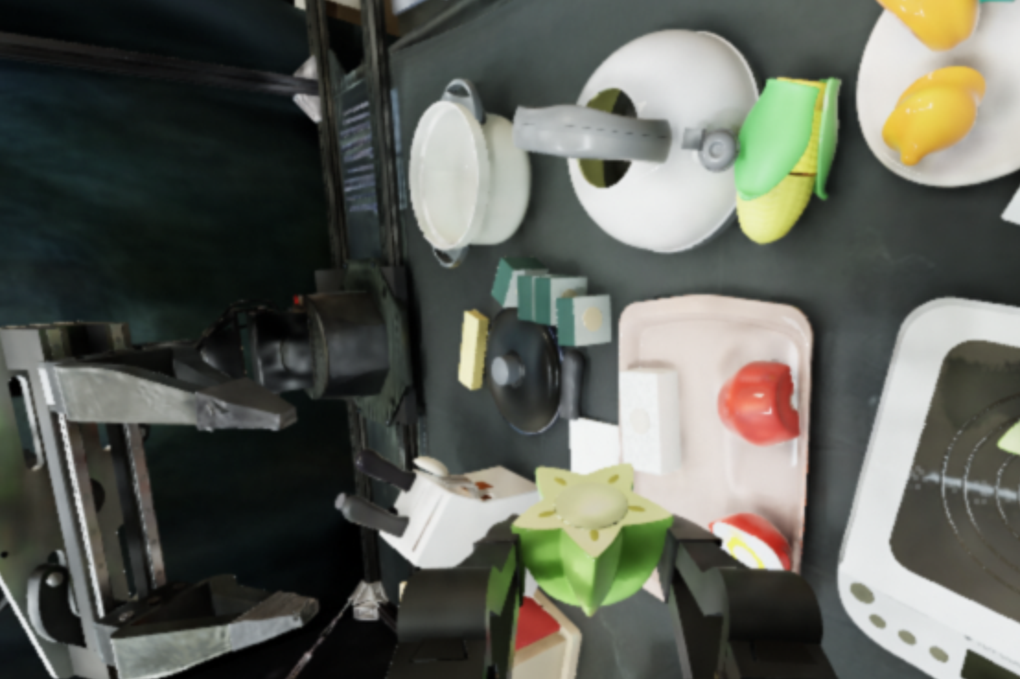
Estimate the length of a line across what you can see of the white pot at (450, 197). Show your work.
Real size ≈ 12.5 cm
Edge pixels: (429, 106), (502, 242)
Apparent size = sqrt((502 - 429)^2 + (242 - 106)^2) = 154 px
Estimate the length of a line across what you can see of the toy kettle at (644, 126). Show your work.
Real size ≈ 11.8 cm
Edge pixels: (606, 59), (711, 240)
Apparent size = sqrt((711 - 606)^2 + (240 - 59)^2) = 209 px
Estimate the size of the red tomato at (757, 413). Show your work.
Real size ≈ 5.1 cm
Edge pixels: (752, 361), (761, 447)
Apparent size = sqrt((761 - 752)^2 + (447 - 361)^2) = 86 px
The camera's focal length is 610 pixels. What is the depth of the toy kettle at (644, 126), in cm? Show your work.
Depth = focal length * real size / apparent size = 610 * 11.8 / 209 = 34.4 cm
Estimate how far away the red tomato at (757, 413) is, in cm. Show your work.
Depth = focal length * real size / apparent size = 610 * 5.1 / 86 = 36.2 cm
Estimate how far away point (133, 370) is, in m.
0.22
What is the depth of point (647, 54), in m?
0.33
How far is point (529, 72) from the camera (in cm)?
49.5
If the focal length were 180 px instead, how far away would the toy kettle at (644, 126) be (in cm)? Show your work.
Depth = focal length * real size / apparent size = 180 * 11.8 / 209 = 10.2 cm
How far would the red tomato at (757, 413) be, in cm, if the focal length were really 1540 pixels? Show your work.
Depth = focal length * real size / apparent size = 1540 * 5.1 / 86 = 91.3 cm
